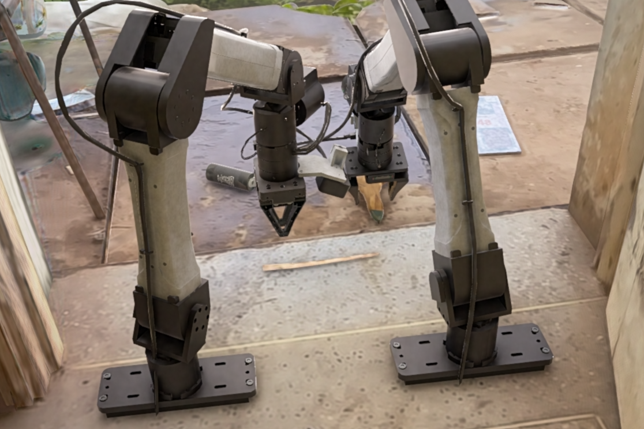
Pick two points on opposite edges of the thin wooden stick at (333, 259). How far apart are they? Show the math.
Physical size ≈ 17.8 cm
Edges: (262, 268), (375, 255)
Apparent size = √((375 − 262)² + (268 − 255)²) = 114 px
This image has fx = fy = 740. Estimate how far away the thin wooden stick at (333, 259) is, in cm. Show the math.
Distance = focal length × physical size / apparent size = 740 × 17.8 / 114 = 115.5 cm
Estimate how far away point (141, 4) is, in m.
0.76
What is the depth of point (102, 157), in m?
1.50
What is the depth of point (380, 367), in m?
0.97
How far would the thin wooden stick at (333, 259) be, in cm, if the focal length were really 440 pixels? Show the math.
Distance = focal length × physical size / apparent size = 440 × 17.8 / 114 = 68.7 cm
